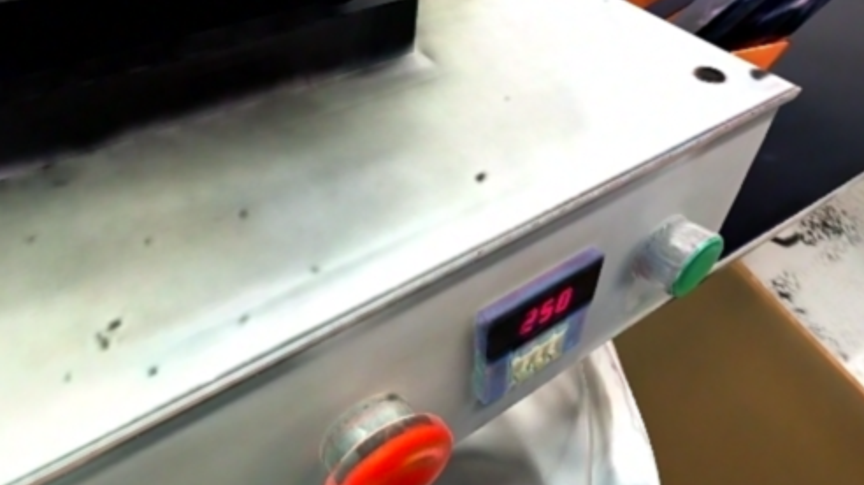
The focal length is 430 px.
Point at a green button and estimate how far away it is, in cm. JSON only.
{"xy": [713, 250], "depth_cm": 16.0}
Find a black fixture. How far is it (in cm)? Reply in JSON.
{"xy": [250, 7], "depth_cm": 10.1}
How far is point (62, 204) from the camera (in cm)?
12.0
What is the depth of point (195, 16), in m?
0.096
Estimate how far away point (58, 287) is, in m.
0.103
